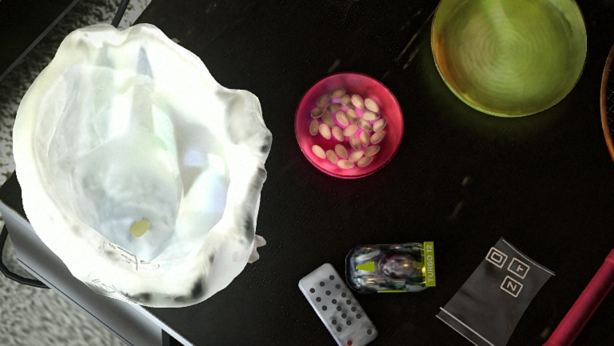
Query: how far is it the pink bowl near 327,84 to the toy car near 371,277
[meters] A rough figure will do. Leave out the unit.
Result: 0.2
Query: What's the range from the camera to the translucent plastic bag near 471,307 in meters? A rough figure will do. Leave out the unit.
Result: 2.2
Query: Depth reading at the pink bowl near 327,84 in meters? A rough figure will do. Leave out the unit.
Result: 2.2
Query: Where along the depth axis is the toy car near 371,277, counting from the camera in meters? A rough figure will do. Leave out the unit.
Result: 2.2
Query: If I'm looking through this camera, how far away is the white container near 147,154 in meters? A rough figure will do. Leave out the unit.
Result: 2.1
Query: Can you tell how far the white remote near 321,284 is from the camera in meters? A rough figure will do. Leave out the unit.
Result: 2.2
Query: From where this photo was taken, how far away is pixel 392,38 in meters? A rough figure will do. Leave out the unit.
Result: 2.3
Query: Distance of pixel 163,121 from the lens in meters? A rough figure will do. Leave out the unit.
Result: 2.0
